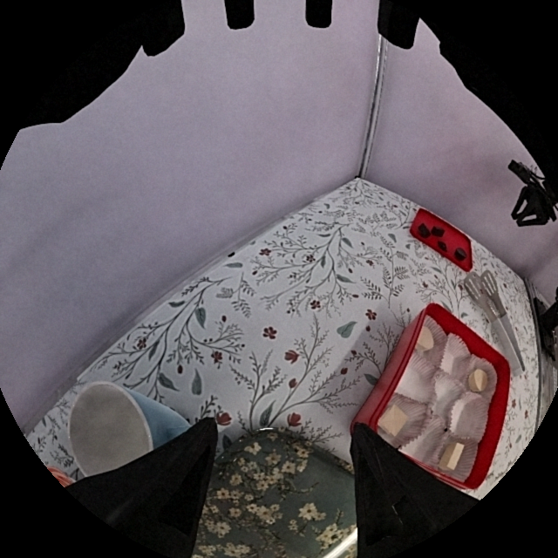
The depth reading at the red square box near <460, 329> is 19.2 cm.
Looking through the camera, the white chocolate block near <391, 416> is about 16.1 cm away.
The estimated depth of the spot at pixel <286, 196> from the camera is 42.2 cm.
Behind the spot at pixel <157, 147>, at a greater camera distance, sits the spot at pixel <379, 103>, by 25.5 cm.
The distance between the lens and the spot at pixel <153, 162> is 18.2 cm.
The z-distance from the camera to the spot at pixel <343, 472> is 13.3 cm.
